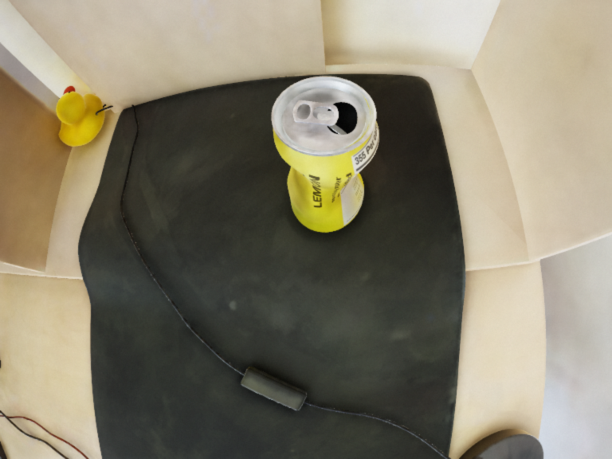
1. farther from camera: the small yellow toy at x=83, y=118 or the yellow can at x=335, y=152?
the small yellow toy
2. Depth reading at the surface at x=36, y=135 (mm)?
253mm
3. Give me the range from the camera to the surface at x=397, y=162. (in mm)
259mm
